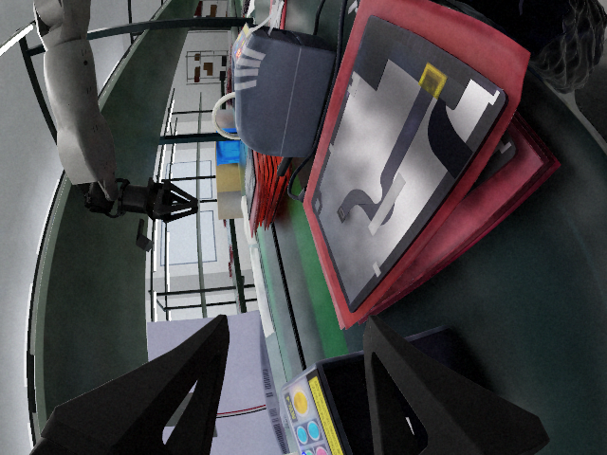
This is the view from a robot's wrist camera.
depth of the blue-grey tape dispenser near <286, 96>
It's roughly 375 millimetres from the lens.

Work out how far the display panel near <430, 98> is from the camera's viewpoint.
About 143 millimetres from the camera.

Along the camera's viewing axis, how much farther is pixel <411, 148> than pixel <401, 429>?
Approximately 93 millimetres.

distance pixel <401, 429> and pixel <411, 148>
Somewhere around 156 millimetres.

